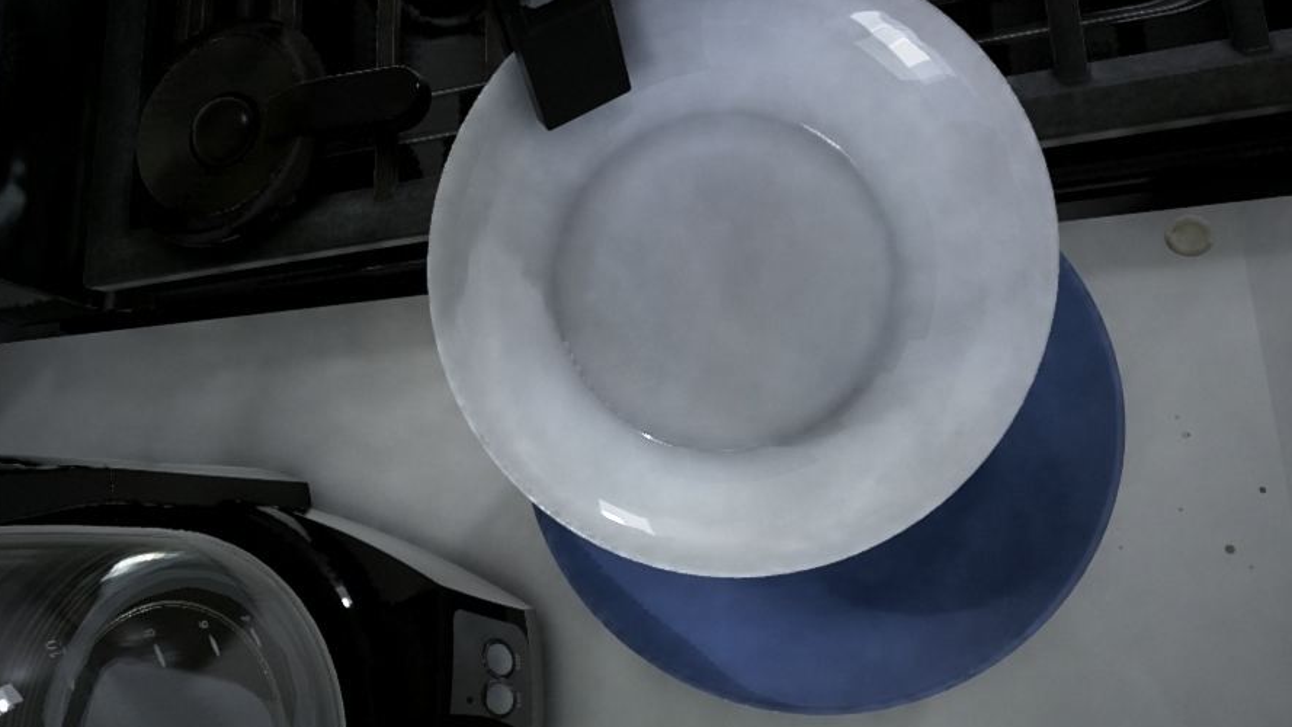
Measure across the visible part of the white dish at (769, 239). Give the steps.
Actual span ≈ 13.7 cm
Edges: (427, 284), (1058, 284)
Apparent span = 1058 - 427 = 631 px
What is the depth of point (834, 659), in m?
0.243
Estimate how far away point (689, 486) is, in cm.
18.8
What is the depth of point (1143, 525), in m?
0.254
